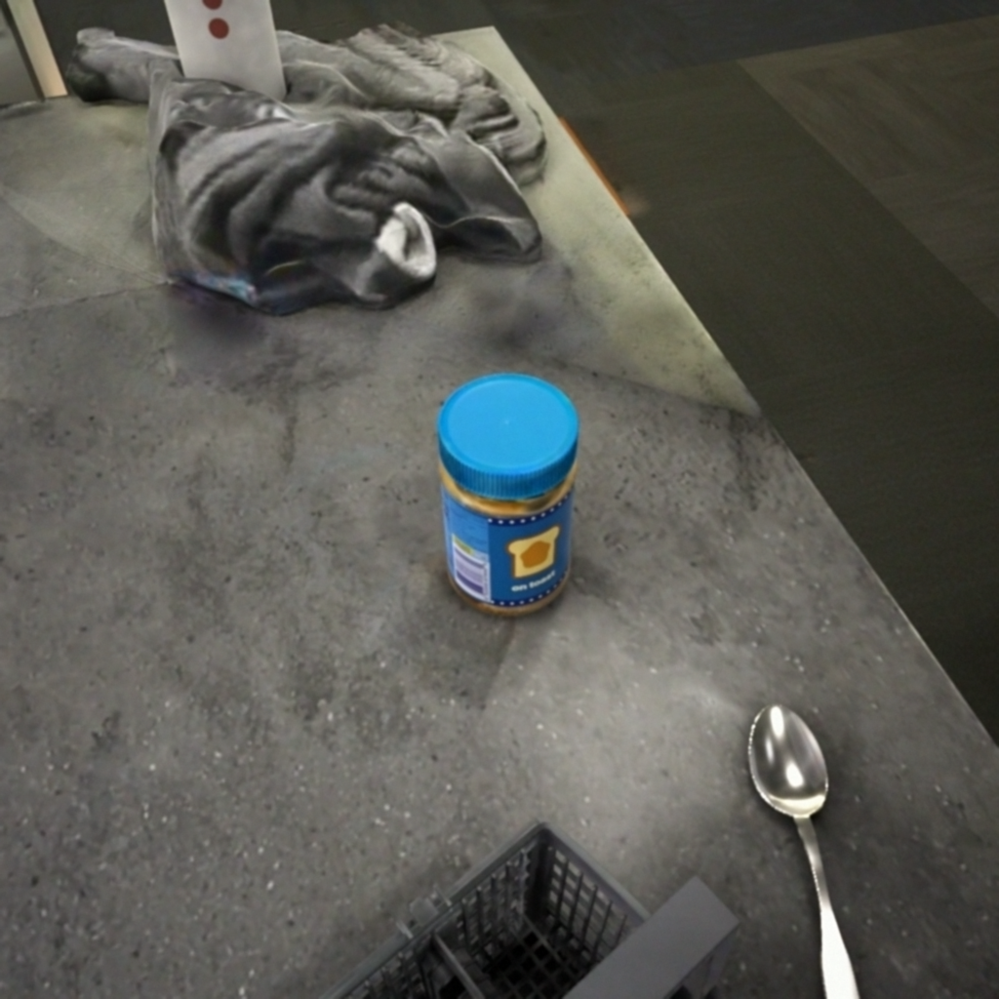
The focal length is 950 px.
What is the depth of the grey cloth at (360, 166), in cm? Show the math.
Real size ≈ 33.6 cm
Edge pixels: (151, 171), (547, 163)
Size in pixels = sqrt((547 - 151)^2 + (171 - 163)^2) = 396 px
Depth = focal length * real size / size in pixels = 950 * 33.6 / 396 = 80.6 cm
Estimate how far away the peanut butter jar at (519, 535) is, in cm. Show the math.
Real size ≈ 7.0 cm
Edge pixels: (445, 534), (570, 537)
Size in pixels = sqrt((570 - 445)^2 + (537 - 534)^2) = 125 px
Depth = focal length * real size / size in pixels = 950 * 7.0 / 125 = 53.2 cm
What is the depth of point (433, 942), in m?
0.352
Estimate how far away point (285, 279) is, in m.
0.732
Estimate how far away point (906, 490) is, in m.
1.872
